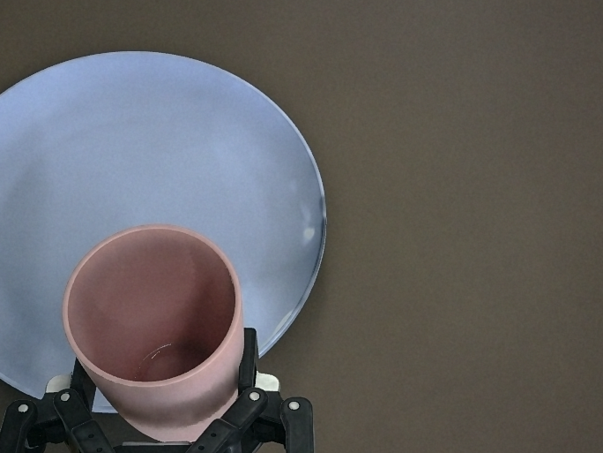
Question: Given point [151, 232] and point [490, 229], return the one closer to the camera.
Answer: point [151, 232]

Question: How far away from the viewer does point [167, 313] sit? Answer in millimeters.
Answer: 750

Question: The pink cup at [183, 315] is how far from point [167, 313]? Answer in millimeters.
Answer: 8

Question: Estimate the camera's range to the pink cup at [183, 315]. Answer in millimeters.
Answer: 752

